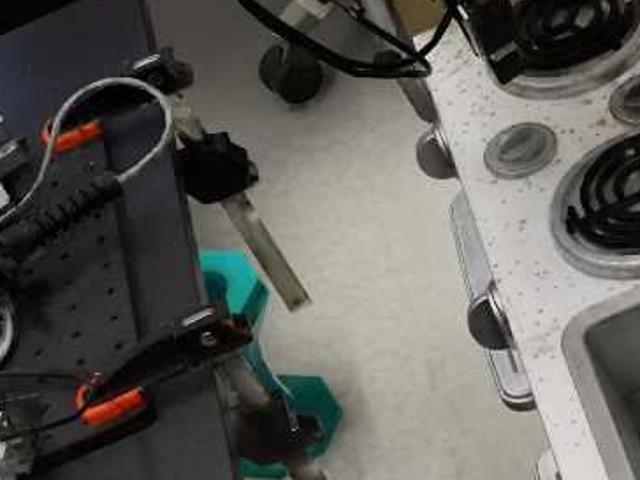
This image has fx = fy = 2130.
Q: Find the depth of point (431, 443). (in m)
A: 2.12 meters
Q: Find the depth of point (429, 225). (in m)
A: 2.35 meters
Q: Find the depth of point (454, 389). (in m)
A: 2.16 meters
Q: Find the depth of point (385, 283). (in m)
A: 2.32 meters
Q: Find the depth of point (503, 108). (in m)
A: 1.54 meters
Q: Find the depth of point (292, 366). (in m)
A: 2.28 meters
